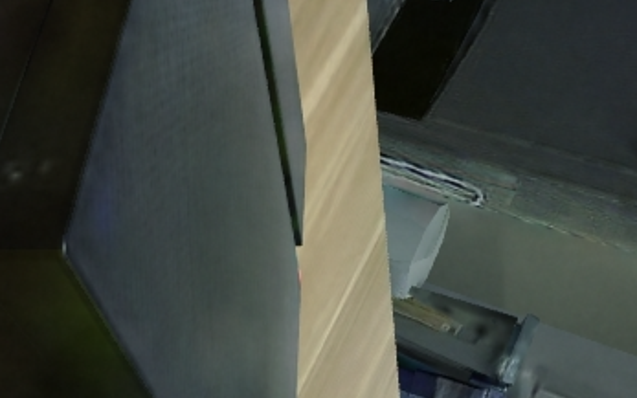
> Of pixel (254, 210) and pixel (33, 129), is the latter farther from the camera? Yes or no?
No
> What is the depth value of the black flat square box seen at (109, 151)?
Approximately 62 mm
> What's the camera's distance to pixel (116, 367)?
Approximately 66 mm
